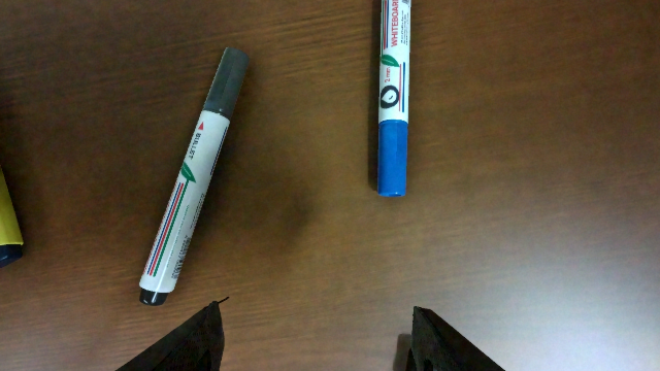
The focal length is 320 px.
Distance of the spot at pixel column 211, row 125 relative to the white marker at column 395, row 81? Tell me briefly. 0.098 meters
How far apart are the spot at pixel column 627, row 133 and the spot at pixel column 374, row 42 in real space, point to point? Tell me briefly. approx 0.145 meters
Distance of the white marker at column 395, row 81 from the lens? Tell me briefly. Roughly 0.165 meters from the viewpoint.
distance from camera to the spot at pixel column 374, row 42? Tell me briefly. That's 0.185 meters.
